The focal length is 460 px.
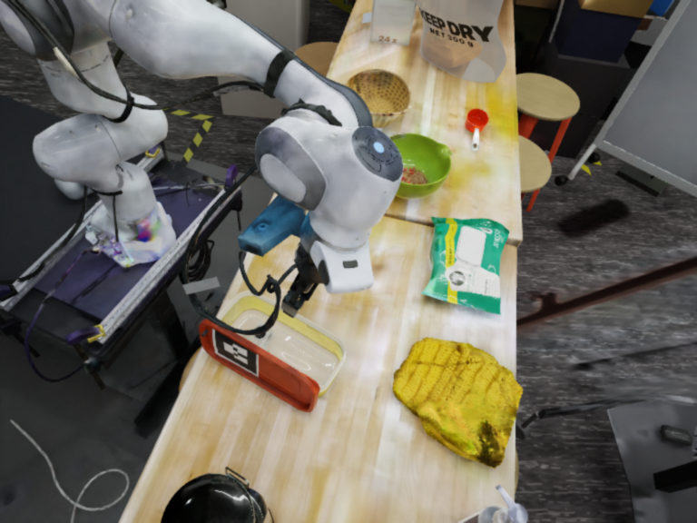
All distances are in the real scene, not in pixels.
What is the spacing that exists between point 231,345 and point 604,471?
164.4cm

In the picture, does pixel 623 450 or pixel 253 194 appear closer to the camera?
pixel 623 450

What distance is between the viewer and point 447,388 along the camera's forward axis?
2.746ft

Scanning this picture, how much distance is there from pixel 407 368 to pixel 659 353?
70.00 inches

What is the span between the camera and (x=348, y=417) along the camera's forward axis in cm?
81.7

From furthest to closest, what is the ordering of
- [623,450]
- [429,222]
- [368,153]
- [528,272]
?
[528,272] > [623,450] > [429,222] > [368,153]

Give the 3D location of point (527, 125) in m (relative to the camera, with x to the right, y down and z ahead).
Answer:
(0.793, -0.600, 2.046)

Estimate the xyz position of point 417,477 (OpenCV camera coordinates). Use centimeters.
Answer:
(11.5, 35.8, 76.8)

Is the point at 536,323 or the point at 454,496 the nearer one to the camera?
the point at 454,496

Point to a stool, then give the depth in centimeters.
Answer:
(539, 88), 210.3 centimeters

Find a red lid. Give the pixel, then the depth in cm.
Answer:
(291, 389), 79.6 cm

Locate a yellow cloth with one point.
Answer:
(480,395)

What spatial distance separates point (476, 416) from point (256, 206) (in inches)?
72.03

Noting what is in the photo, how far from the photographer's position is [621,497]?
1.700 m

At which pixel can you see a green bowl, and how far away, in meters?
[417,151], 1.197 meters

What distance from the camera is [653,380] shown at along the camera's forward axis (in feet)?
6.529

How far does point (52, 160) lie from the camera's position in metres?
0.846

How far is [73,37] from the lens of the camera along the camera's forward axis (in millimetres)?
613

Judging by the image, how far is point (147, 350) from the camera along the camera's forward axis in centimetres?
177.1

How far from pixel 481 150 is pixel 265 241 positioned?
889 millimetres

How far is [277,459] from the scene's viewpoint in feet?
2.508
